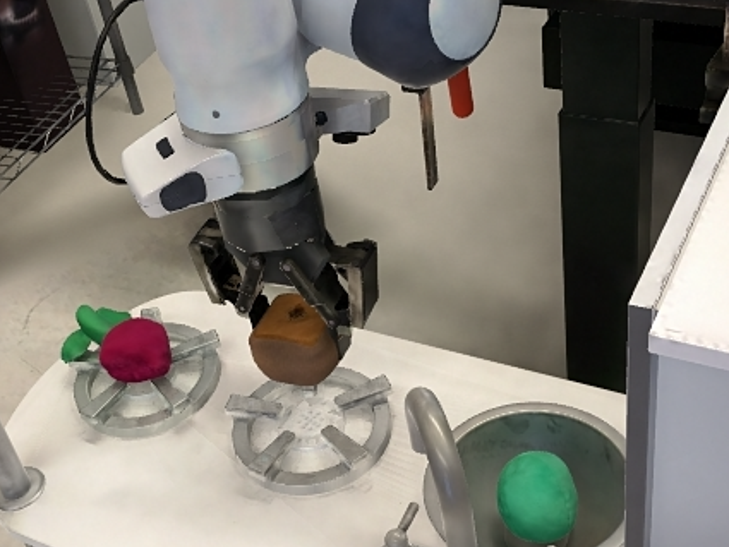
Query: Please determine how far apart the green ball located at 524,480 and the orange brown block located at 282,331 are.
Options: 21.6cm | 42.5cm
Result: 21.6cm
Query: I wonder if the tap spout located at 455,499 is further away from the camera than the toy located at 144,360.
Options: No | Yes
Result: No
Query: Tell me how far it is between the tap spout located at 455,499 and the point at 693,7.
Options: 23.0cm | 146.5cm | 42.7cm | 79.0cm
Result: 42.7cm
Query: How far off is the point at 563,427 from whoever took this picture?
Options: 43.4cm | 87.3cm
Result: 87.3cm
